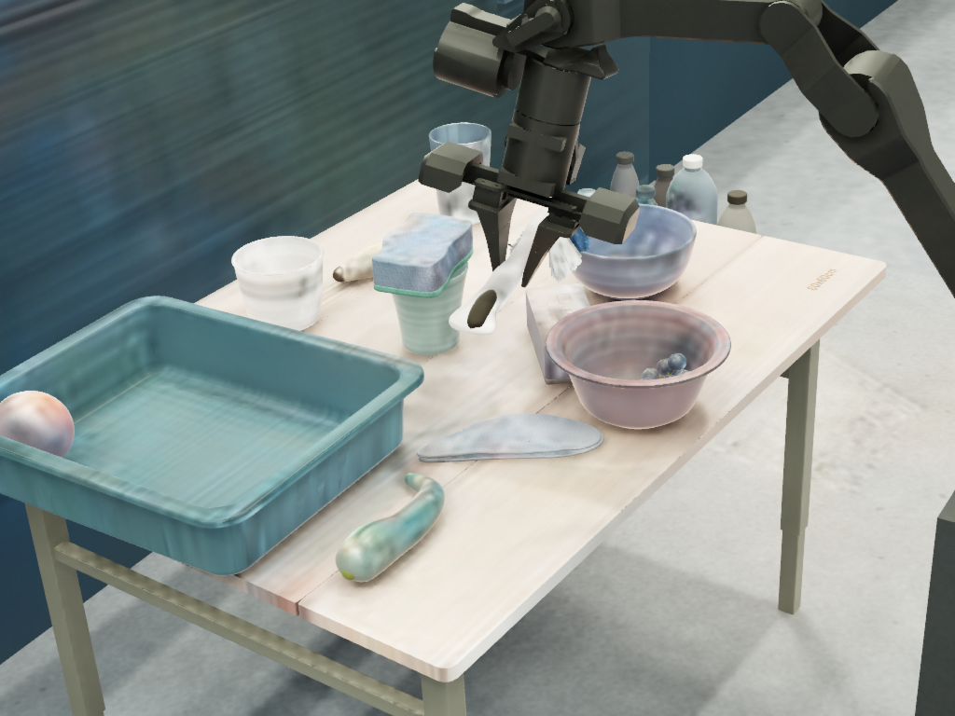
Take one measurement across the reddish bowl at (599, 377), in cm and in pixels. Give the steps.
Actual size ≈ 14.4 cm
Edges: (555, 364), (721, 364)
Size in the image = 721 - 555 = 166 px
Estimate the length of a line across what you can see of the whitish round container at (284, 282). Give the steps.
Actual size ≈ 8.6 cm
Edges: (238, 280), (322, 284)
Size in the image = √((322 - 238)² + (284 - 280)²) = 84 px
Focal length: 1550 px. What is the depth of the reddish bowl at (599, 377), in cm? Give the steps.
Distance from the camera = focal length × actual size / size in the image = 1550 × 14.4 / 166 = 134.5 cm
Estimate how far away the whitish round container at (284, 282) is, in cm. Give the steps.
Distance from the camera = focal length × actual size / size in the image = 1550 × 8.6 / 84 = 158.7 cm
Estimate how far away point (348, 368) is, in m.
1.397
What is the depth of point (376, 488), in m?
1.328
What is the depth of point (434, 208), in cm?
185.9
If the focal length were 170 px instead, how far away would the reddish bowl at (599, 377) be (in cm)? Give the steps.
Distance from the camera = focal length × actual size / size in the image = 170 × 14.4 / 166 = 14.7 cm
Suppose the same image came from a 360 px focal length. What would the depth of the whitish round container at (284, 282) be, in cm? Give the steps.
Distance from the camera = focal length × actual size / size in the image = 360 × 8.6 / 84 = 36.9 cm
